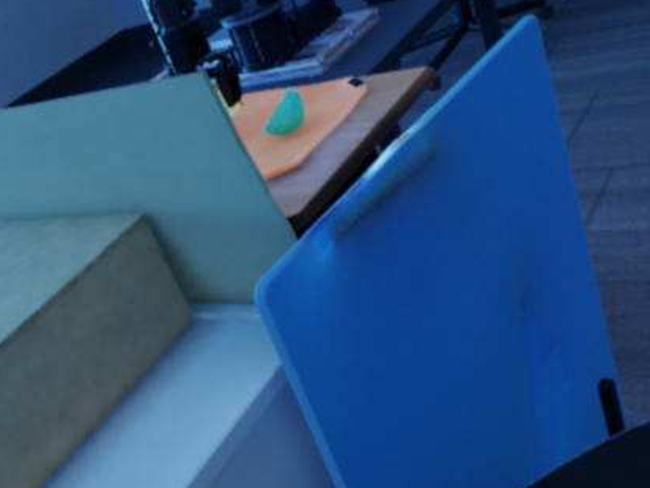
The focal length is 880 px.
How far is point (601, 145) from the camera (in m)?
2.35
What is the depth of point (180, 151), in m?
0.80
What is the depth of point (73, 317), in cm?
82.4
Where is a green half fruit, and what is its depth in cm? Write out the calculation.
Pixel: (290, 106)
Opposite edges: (277, 135), (300, 97)
Size in the image = sqrt((300 - 277)**2 + (135 - 97)**2) = 44 px
Real size ~ 4.9 cm
Depth = focal length * real size / size in the image = 880 * 4.9 / 44 = 98.0 cm
